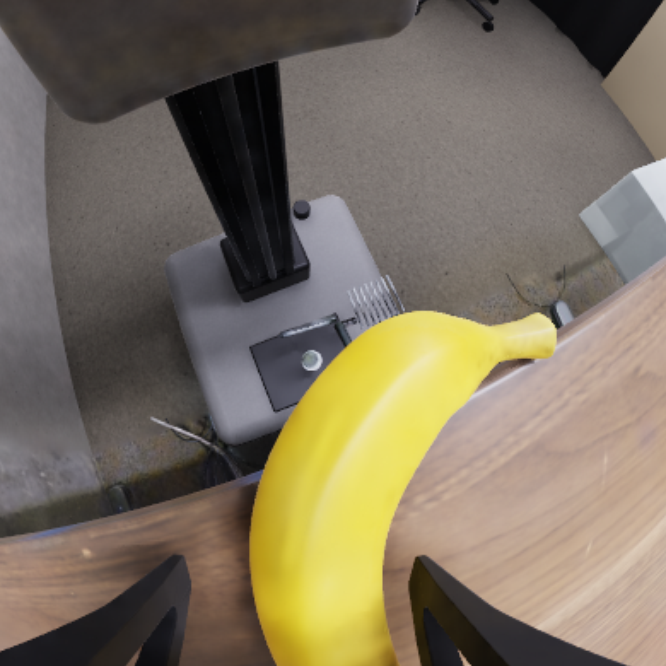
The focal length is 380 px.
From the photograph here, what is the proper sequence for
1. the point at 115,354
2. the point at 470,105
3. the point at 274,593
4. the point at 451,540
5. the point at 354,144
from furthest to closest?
the point at 470,105, the point at 354,144, the point at 115,354, the point at 451,540, the point at 274,593

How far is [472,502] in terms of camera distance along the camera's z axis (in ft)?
0.385

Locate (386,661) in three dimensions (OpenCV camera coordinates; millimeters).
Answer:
(17, 91, 78)

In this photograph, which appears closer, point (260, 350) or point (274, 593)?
point (274, 593)

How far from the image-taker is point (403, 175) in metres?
1.118

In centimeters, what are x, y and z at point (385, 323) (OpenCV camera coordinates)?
(1.5, -0.3, 10.6)

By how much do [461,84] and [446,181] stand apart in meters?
0.520

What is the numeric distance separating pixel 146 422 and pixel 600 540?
1035 mm

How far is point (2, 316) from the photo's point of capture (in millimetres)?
677

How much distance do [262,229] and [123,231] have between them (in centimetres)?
76.6

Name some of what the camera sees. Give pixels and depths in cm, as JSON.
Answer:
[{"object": "yellow banana", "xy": [304, 576], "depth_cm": 7.7}]

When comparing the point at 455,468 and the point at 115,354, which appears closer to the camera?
the point at 455,468

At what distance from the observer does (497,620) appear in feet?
0.177

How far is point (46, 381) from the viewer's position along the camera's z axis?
2.614 ft

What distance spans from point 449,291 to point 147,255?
89.0 centimetres

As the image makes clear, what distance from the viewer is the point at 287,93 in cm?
115.6

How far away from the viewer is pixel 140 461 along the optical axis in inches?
35.88

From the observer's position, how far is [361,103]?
3.823 feet
